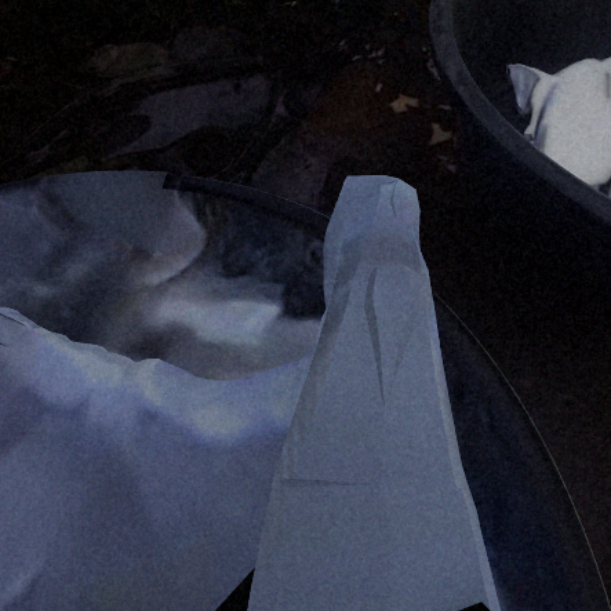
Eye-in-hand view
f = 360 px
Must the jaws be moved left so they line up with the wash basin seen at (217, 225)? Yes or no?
yes

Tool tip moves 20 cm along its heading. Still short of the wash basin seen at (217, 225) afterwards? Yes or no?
no

